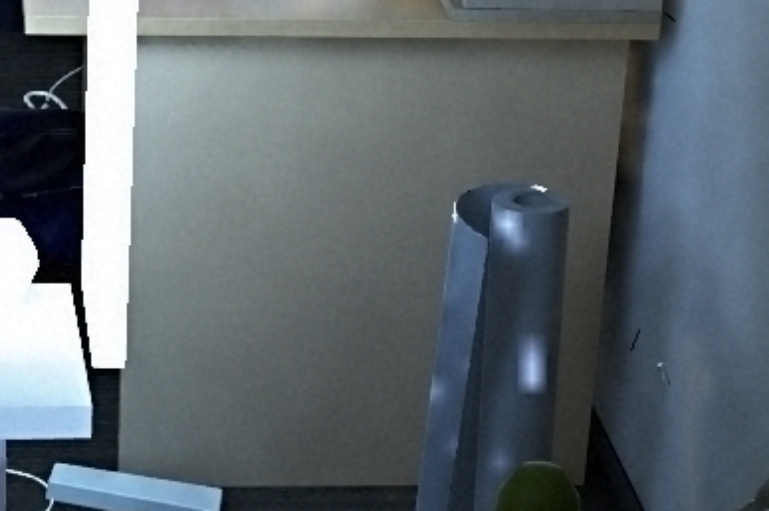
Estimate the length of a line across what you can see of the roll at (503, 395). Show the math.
True span ≈ 16.1 cm
Edges: (432, 386), (556, 402)
Apparent span = √((556 − 432)² + (402 − 386)²) = 125 px
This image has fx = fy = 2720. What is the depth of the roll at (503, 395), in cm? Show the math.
Depth = focal length × true span / apparent span = 2720 × 16.1 / 125 = 350.3 cm
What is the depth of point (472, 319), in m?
3.358
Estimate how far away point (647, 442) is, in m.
3.740
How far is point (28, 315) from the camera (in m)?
2.590
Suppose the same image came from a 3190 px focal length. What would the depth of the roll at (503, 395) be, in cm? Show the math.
Depth = focal length × true span / apparent span = 3190 × 16.1 / 125 = 410.9 cm
